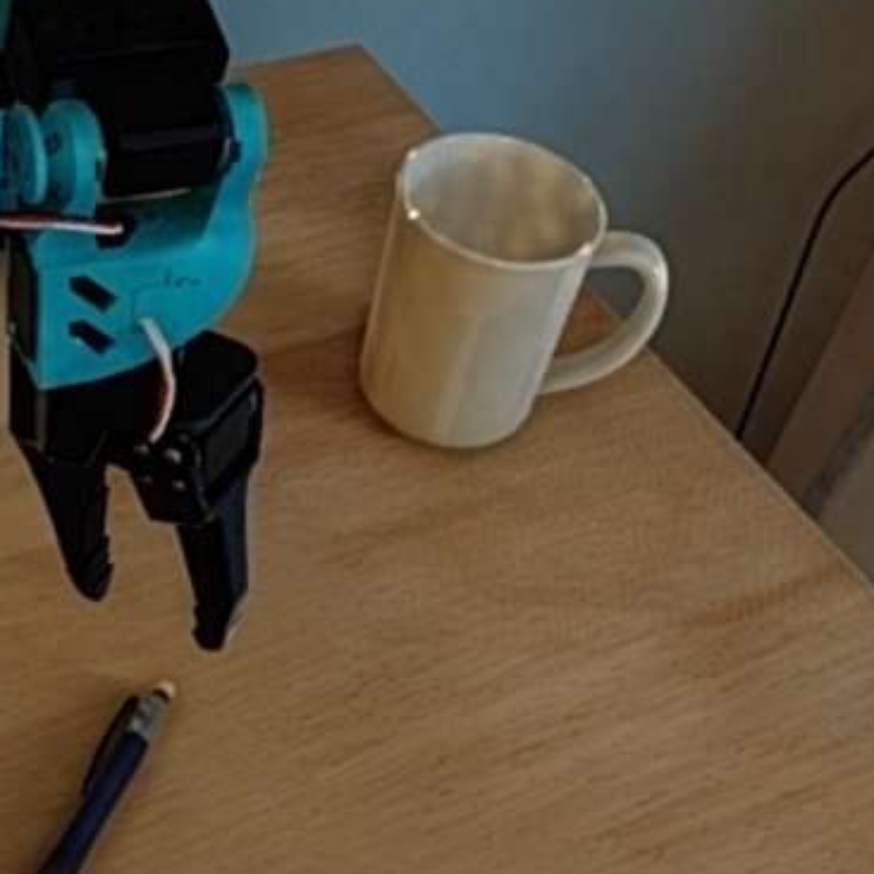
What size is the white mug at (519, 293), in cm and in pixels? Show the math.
True size ~ 11.4 cm
Edges: (490, 443), (548, 150)
Size in the image = sqrt((548 - 490)**2 + (443 - 150)**2) = 299 px
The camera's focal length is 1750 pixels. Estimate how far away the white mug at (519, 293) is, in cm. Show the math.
Depth = focal length * true size / size in the image = 1750 * 11.4 / 299 = 66.7 cm
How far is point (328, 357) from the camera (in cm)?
72.0
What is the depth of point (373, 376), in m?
0.689
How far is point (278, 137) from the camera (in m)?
0.815
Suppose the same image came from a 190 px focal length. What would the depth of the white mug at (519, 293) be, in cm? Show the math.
Depth = focal length * true size / size in the image = 190 * 11.4 / 299 = 7.2 cm
